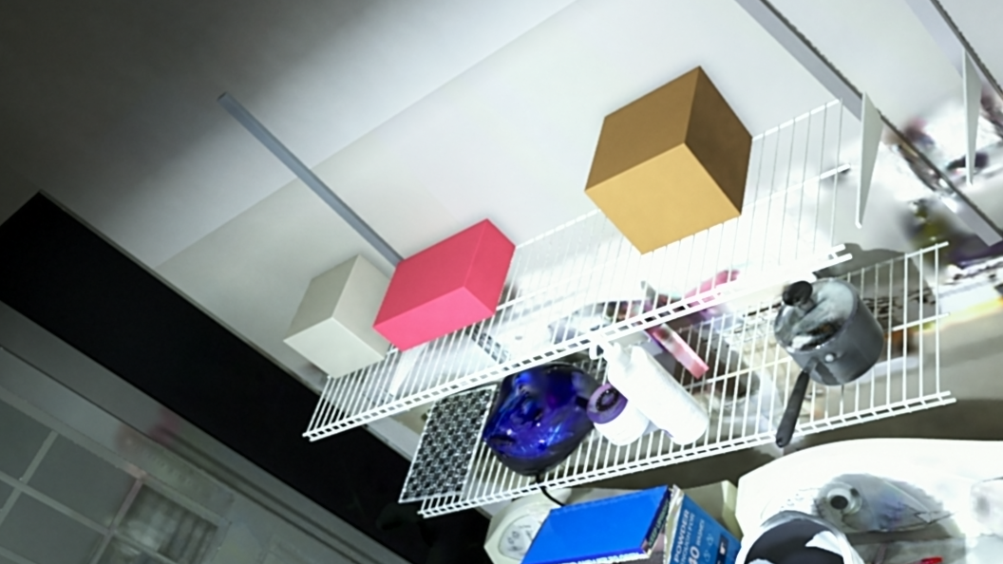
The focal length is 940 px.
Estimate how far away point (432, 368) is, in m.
2.249
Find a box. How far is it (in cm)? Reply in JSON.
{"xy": [478, 252], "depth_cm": 171.7}
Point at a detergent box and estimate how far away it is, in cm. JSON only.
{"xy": [653, 556], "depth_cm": 197.2}
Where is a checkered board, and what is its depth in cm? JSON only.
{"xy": [435, 452], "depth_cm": 216.3}
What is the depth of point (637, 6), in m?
1.344
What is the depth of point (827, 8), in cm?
128.1
